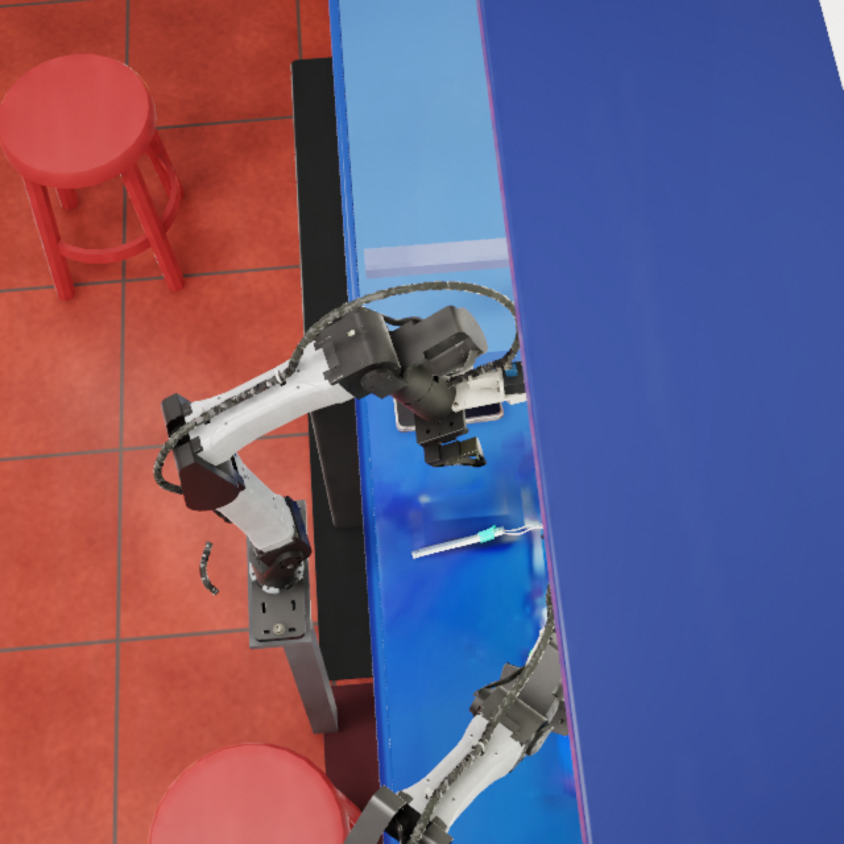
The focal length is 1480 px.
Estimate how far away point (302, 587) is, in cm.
202.0
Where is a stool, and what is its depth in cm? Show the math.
Location: (45, 135)
Endpoints: (55, 58), (123, 259)
Size in pixels = √((123 − 55)² + (259 − 58)²) = 212 px
Real size ≈ 40.7 cm
Distance from the camera = focal length × real size ÷ size in pixels = 1480 × 40.7 ÷ 212 = 284.1 cm
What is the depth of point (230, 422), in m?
1.609
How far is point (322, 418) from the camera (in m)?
2.455
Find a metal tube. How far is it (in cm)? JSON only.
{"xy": [479, 538], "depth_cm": 204.5}
